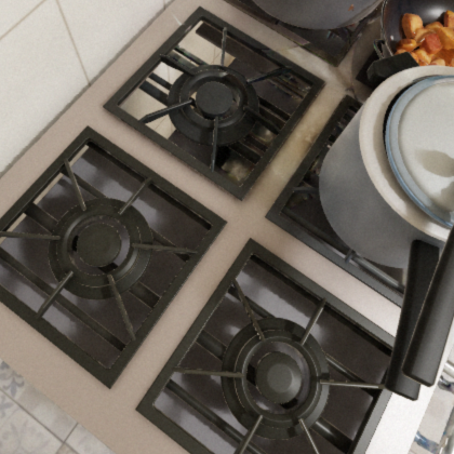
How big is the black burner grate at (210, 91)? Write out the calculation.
True size ≈ 30.5 cm
Opposite edges: (153, 53), (283, 141)
Size in the image = √((283 − 153)² + (141 − 53)²) = 157 px
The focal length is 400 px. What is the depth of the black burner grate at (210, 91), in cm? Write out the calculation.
Depth = focal length × true size ÷ size in the image = 400 × 30.5 ÷ 157 = 77.7 cm
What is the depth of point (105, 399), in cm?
58.1
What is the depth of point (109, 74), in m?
0.769
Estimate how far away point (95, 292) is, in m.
0.651
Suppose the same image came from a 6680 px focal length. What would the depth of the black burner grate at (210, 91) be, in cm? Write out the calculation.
Depth = focal length × true size ÷ size in the image = 6680 × 30.5 ÷ 157 = 1297.7 cm
